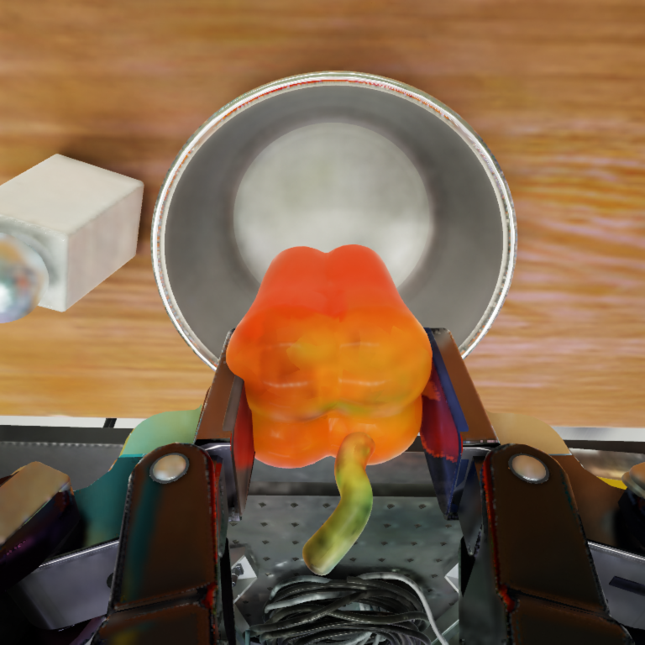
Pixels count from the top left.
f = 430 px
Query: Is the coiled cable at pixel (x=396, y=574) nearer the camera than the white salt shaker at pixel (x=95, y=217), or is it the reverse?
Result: Comparing the coiled cable at pixel (x=396, y=574) and the white salt shaker at pixel (x=95, y=217), the smaller distance from the camera belongs to the white salt shaker.
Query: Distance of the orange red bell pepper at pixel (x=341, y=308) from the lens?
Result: The scene depth at the orange red bell pepper at pixel (x=341, y=308) is 8.9cm.
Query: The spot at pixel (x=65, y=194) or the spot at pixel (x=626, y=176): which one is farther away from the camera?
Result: Between the spot at pixel (x=65, y=194) and the spot at pixel (x=626, y=176), the object deeper in the scene is the spot at pixel (x=626, y=176).
